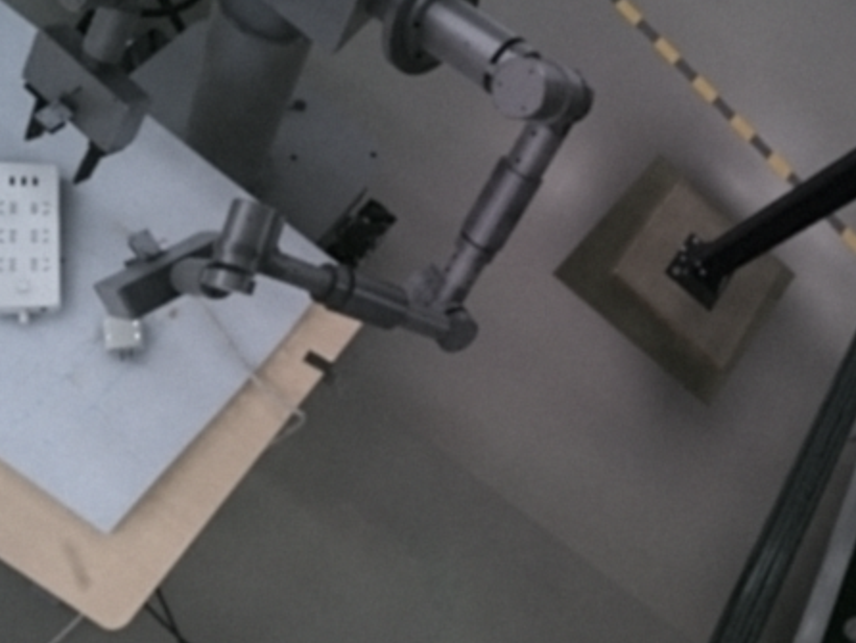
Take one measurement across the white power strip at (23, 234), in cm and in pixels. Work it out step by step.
True size: about 22.9 cm
Endpoints: (23, 163), (23, 321)
Size in pixels = 321 - 163 = 158 px
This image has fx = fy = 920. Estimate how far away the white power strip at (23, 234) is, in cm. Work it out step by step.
Depth = focal length * true size / size in pixels = 920 * 22.9 / 158 = 133.3 cm
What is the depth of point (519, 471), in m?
2.21
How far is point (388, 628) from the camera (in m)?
1.95
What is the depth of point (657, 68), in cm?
290.4
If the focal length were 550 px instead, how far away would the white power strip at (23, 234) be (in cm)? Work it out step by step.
Depth = focal length * true size / size in pixels = 550 * 22.9 / 158 = 79.7 cm
